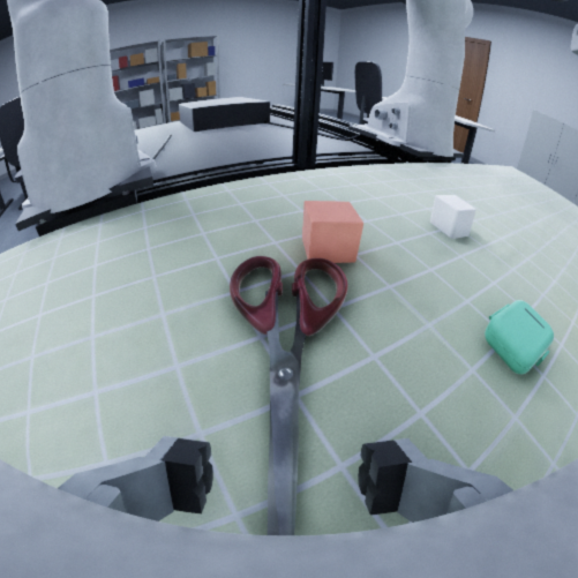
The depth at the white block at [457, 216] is 22.7cm.
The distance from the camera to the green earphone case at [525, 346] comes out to 12.4cm.
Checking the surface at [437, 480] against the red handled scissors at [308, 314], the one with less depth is the surface at [437, 480].
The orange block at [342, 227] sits 18.3cm from the camera.
